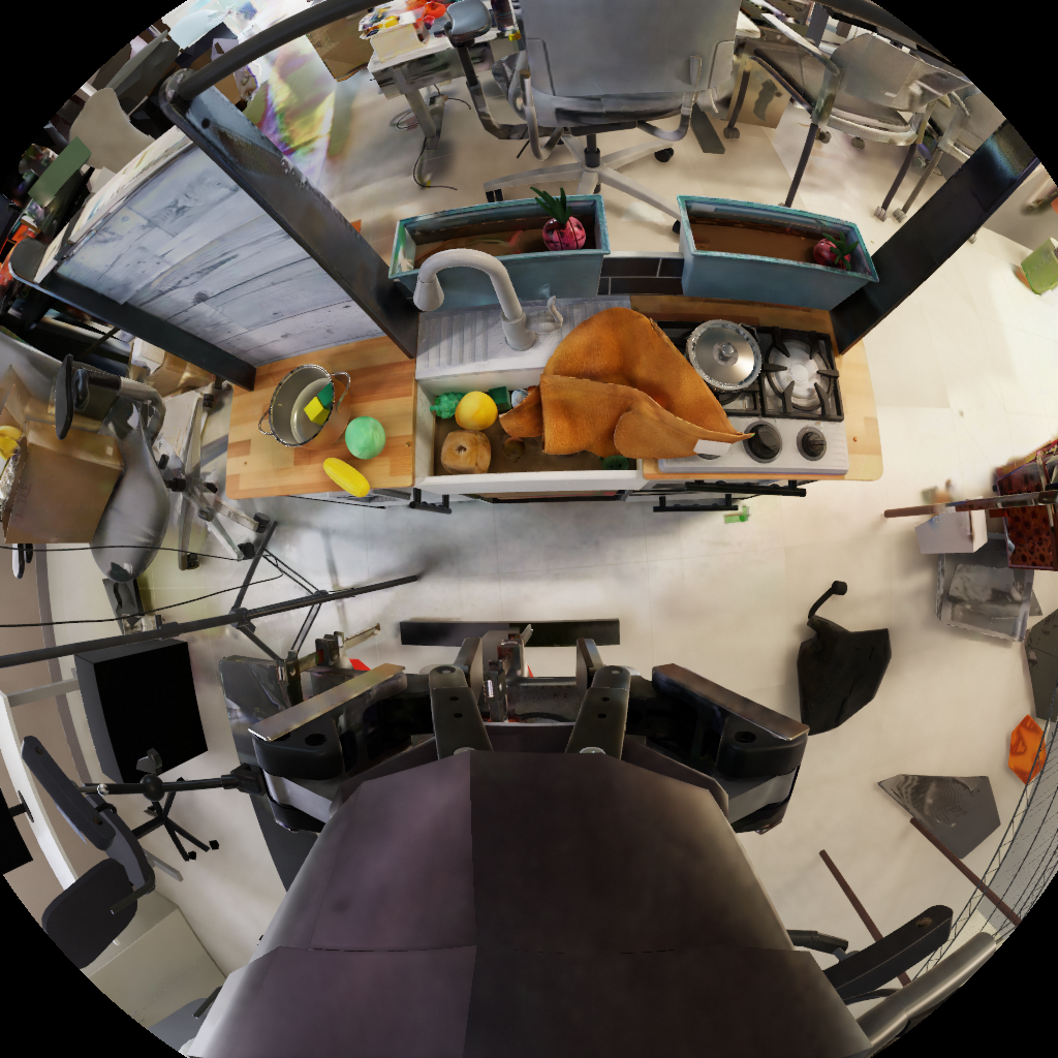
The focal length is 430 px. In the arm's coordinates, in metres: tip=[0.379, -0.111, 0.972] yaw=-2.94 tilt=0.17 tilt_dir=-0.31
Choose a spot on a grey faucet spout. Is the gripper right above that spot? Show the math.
Grey faucet spout: pixel (457, 257)
Going straight down, the gripper lands at: (582, 557)
Error right in the picture: about -0.102 m
Error up in the picture: about 0.338 m
Picture right, in the arm's axes = (cos(yaw), sin(yaw)) = (cos(-2.94), sin(-2.94)) = (-0.980, -0.200)
Picture up, in the arm's axes = (-sin(yaw), cos(yaw)) = (0.200, -0.980)
Move = error right * picture right + error up * picture up = -0.102 * (-0.980, -0.200) + 0.338 * (0.200, -0.980) = (0.168, -0.311) m
Goal = tip + move = (0.379, -0.111) + (0.168, -0.311) = (0.547, -0.422) m
Distance to move = sqrt(0.168^2 + (-0.311)^2) = 0.353 m
Lined up (within 0.02 m)? 0.353 >= 0.02, so no
